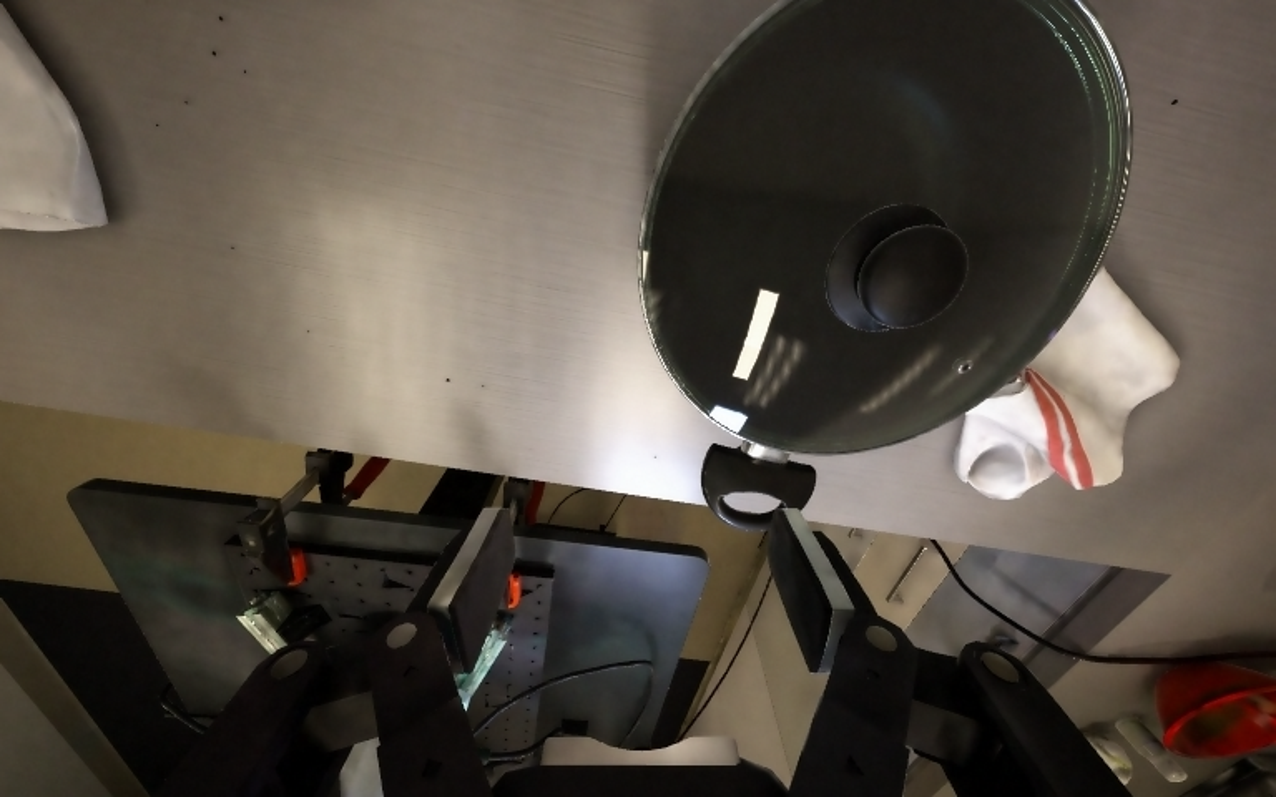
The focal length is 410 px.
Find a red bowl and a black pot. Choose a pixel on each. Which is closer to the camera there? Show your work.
Red bowl: at (1200, 701), depth ≈ 50.8 cm
Black pot: at (726, 469), depth ≈ 28.5 cm
Compare the depths: 28.5 < 50.8
Answer: black pot
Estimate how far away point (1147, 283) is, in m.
0.330
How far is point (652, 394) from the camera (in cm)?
37.5
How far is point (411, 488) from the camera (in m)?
1.574
